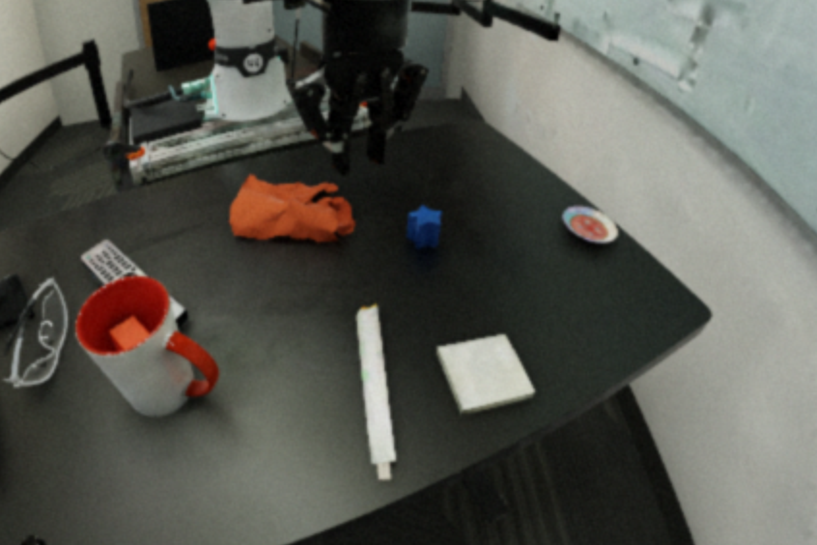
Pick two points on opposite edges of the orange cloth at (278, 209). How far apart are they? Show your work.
Physical size ≈ 16.4 cm
Edge pixels: (231, 204), (351, 218)
Size in pixels = √((351 - 231)² + (218 - 204)²) = 121 px
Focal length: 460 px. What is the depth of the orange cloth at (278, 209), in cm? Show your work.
Depth = focal length × physical size / size in pixels = 460 × 16.4 / 121 = 62.3 cm
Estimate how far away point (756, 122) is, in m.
0.732
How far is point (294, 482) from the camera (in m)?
0.359
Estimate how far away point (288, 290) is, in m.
0.522
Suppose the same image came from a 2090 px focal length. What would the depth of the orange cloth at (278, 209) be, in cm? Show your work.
Depth = focal length × physical size / size in pixels = 2090 × 16.4 / 121 = 283.3 cm
